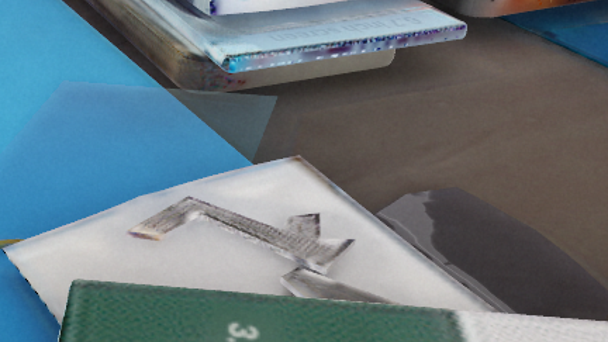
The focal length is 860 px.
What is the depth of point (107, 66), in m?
0.228
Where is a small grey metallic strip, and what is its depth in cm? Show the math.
Pixel: (304, 230)
Edges: (157, 212), (350, 249)
Size in the image = √((350 − 157)² + (249 − 212)²) = 197 px
Physical size ≈ 3.4 cm
Depth = focal length × physical size / size in the image = 860 × 3.4 / 197 = 14.8 cm
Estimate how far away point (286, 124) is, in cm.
21.0
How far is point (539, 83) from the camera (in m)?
0.242
